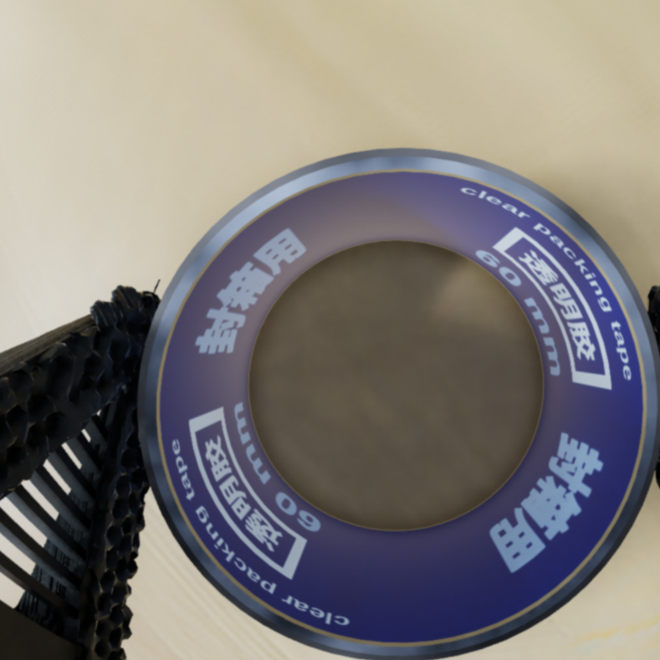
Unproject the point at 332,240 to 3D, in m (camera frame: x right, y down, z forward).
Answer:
(0.000, -0.020, 0.108)

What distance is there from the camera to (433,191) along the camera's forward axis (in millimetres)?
78

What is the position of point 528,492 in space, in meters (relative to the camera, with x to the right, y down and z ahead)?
(0.044, 0.039, 0.101)

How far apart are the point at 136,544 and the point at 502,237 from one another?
0.295ft

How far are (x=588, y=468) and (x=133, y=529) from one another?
0.083m

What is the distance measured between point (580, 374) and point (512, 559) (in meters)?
0.041

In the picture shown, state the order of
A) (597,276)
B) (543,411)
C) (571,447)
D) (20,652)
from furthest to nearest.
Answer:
(543,411)
(571,447)
(597,276)
(20,652)

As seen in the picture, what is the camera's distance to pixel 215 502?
8.4 centimetres

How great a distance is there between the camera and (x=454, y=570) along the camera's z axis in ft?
0.296

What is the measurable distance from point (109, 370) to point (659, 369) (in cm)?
8.6

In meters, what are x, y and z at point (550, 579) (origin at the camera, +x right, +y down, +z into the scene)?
(0.035, 0.044, 0.068)

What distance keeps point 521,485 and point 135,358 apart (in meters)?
0.090

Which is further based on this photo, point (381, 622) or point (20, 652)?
point (381, 622)

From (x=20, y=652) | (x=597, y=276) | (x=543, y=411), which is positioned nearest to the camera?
(x=20, y=652)

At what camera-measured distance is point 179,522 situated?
7.1cm

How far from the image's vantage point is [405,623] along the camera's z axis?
7.4 centimetres

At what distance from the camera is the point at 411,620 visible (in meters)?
0.075

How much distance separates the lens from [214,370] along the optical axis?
9.7cm

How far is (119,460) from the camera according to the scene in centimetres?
7.2

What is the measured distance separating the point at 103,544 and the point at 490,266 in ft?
0.332

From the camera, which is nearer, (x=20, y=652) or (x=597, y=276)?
(x=20, y=652)

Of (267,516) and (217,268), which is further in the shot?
(267,516)

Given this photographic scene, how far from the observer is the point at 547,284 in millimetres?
90
